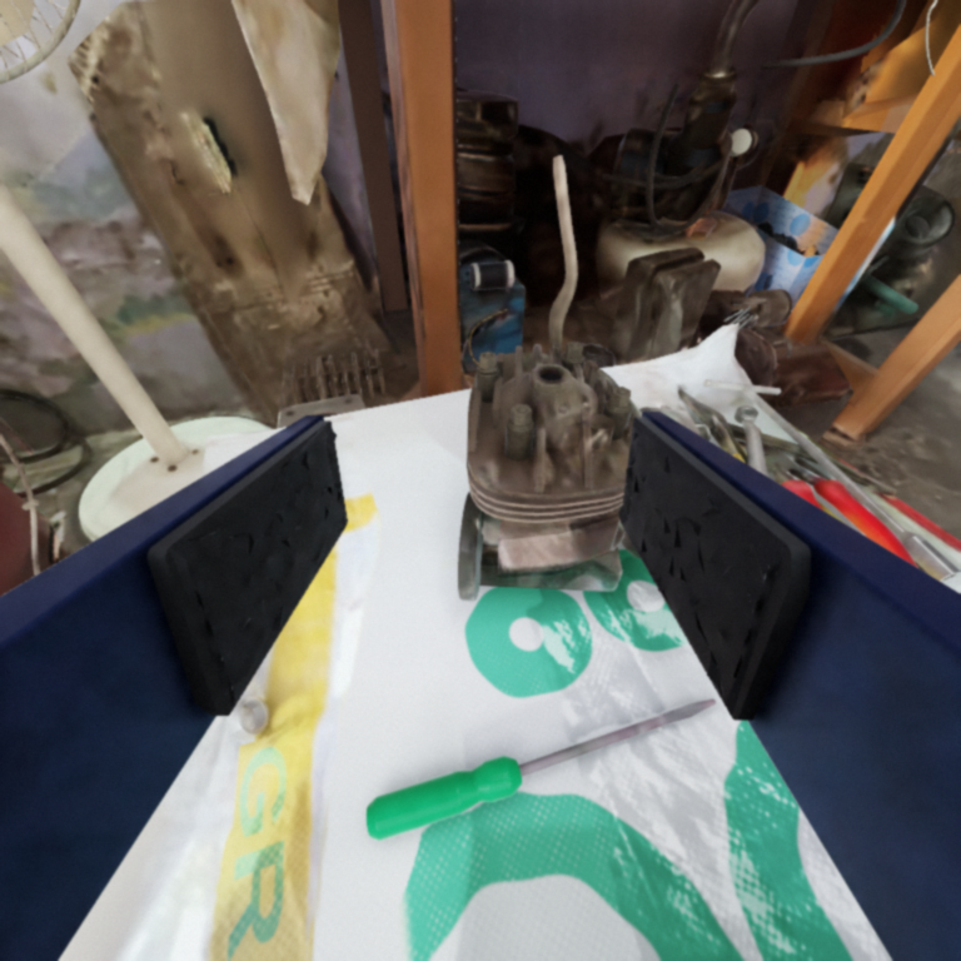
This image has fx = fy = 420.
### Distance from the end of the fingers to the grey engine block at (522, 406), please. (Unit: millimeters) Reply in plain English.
From the fingertips, the distance to the grey engine block at (522, 406) comes to 141mm.

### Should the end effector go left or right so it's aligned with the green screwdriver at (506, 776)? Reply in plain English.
In this image, the green screwdriver at (506, 776) sits on the gripper's right.

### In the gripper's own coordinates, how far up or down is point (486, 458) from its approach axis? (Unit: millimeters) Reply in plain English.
The up/down offset of point (486, 458) from the tool axis, in gripper coordinates, is 51mm down.

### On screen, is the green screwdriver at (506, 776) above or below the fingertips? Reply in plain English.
In the shot, the green screwdriver at (506, 776) is below the fingertips.

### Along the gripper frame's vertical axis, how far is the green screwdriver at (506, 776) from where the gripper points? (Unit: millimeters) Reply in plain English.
The up/down move of the end effector in its own frame that lines it up with the green screwdriver at (506, 776) is 209mm down.

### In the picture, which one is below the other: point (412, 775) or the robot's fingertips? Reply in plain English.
In the picture, point (412, 775) is below the robot's fingertips.

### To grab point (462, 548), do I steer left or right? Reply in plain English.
To center on point (462, 548), the arm must translate left.

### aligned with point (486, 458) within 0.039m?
No.

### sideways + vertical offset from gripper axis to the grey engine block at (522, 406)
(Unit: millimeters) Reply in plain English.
To center the grey engine block at (522, 406) on the tool axis, the gripper moves 20mm right and 19mm down.

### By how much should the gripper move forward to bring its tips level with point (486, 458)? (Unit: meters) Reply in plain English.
Only counting the approach direction, point (486, 458) is forward of the fingertip plane by 0.142m.

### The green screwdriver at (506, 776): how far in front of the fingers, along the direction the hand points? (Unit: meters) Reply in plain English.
Along the gripper's pointing direction, the green screwdriver at (506, 776) lies ahead of the fingertips by 0.062m.

